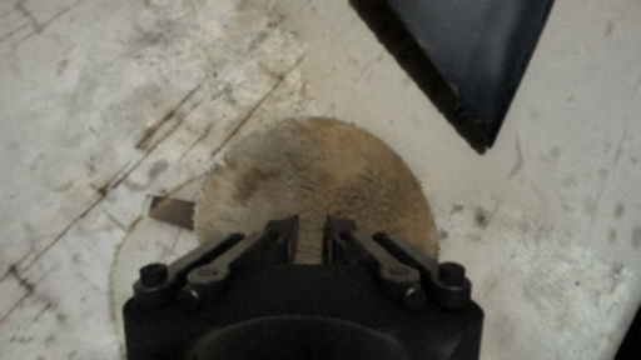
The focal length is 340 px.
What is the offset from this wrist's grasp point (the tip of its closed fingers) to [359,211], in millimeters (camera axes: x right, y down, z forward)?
(29, -4, 3)

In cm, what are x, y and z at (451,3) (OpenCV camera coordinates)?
(8.7, -11.7, 22.5)

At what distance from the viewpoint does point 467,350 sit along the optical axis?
0.081 metres

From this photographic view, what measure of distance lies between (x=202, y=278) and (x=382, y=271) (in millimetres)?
48

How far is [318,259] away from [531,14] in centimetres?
20.3

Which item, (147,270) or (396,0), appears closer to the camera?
(147,270)

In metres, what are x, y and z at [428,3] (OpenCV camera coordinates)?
(0.073, -0.119, 0.229)

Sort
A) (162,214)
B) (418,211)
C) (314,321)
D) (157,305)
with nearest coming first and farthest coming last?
(314,321)
(157,305)
(418,211)
(162,214)

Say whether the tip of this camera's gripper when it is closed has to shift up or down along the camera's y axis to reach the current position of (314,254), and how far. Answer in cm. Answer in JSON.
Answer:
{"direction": "down", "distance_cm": 2.0}

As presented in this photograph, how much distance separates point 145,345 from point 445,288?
0.072 meters

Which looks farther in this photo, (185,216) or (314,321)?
(185,216)

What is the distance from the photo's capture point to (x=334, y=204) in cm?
20.6

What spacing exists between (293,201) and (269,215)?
1.6 centimetres

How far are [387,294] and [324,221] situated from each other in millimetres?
113

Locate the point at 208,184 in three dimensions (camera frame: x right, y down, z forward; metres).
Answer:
(-0.069, 0.003, 0.210)

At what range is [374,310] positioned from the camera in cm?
8.6

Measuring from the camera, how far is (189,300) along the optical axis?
0.274 ft

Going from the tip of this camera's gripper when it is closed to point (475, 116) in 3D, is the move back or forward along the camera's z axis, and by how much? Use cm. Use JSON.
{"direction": "forward", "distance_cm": 2.8}

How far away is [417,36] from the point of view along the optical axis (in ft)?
0.771

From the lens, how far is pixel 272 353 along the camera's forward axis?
0.052 meters

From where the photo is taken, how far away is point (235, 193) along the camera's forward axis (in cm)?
19.9

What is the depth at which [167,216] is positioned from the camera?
0.771 feet

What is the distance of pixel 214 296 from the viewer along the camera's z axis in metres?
0.089

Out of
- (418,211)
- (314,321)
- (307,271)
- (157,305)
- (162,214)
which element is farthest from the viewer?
(162,214)

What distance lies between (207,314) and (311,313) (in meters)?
0.025

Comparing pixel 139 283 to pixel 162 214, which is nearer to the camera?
pixel 139 283

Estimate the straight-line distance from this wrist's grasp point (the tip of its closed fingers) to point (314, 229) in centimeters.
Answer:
0.7
